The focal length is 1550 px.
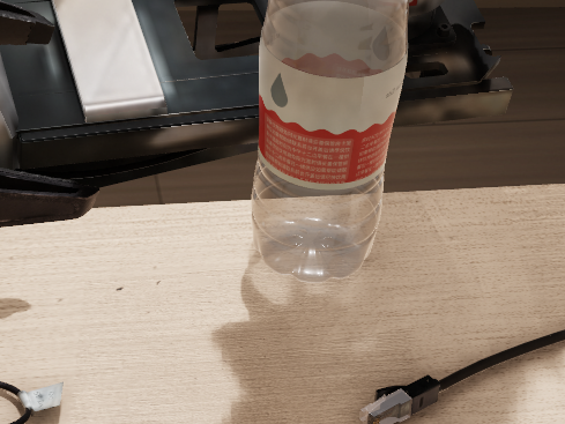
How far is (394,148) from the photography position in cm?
217.5

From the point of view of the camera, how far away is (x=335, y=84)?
0.680 meters

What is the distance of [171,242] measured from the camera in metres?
0.779

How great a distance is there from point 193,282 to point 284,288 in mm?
45

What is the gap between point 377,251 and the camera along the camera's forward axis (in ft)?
2.576

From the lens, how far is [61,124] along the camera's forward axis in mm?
844

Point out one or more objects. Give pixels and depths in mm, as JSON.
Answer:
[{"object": "clear water bottle", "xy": [337, 126], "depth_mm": 695}, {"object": "black usb cable", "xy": [35, 399], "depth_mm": 673}, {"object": "ethernet plug", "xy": [383, 416], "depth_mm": 679}]

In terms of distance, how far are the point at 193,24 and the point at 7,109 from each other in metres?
1.587

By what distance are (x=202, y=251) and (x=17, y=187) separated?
0.616ft

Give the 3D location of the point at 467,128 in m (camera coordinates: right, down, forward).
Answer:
(0.265, -0.119, 2.228)

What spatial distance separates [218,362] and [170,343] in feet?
0.083

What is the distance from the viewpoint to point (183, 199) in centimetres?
204.5

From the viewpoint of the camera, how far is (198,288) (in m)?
0.752

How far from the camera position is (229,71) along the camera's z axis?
2.926 feet

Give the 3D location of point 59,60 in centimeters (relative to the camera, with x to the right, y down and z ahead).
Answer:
(-12.8, -8.7, 88.3)
